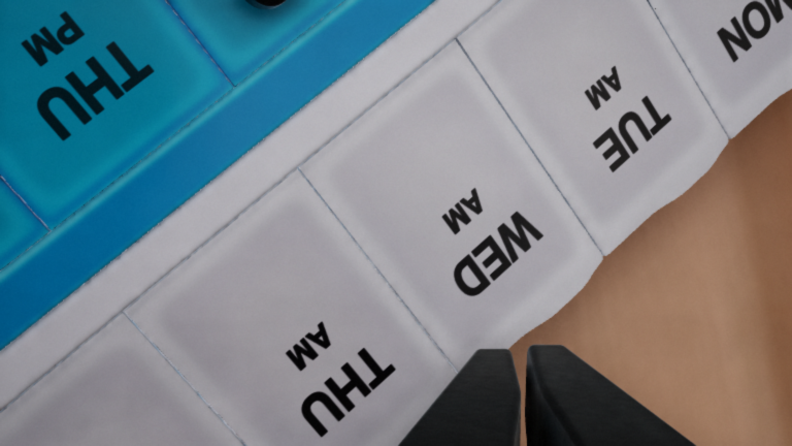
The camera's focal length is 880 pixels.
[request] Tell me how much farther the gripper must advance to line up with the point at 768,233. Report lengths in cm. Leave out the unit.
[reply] 5.6
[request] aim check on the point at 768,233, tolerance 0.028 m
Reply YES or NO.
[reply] NO
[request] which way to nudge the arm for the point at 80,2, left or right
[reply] left
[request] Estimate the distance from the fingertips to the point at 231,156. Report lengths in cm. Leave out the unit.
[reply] 4.4
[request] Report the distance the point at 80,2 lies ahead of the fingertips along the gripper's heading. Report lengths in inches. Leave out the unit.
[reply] 0.2
